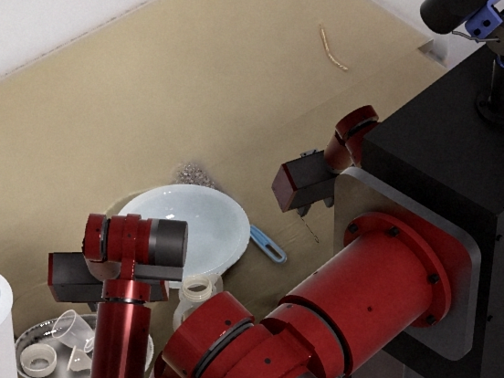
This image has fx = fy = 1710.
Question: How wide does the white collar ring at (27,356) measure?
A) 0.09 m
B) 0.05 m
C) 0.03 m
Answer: B

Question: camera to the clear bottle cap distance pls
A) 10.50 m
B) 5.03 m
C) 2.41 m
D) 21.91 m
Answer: C

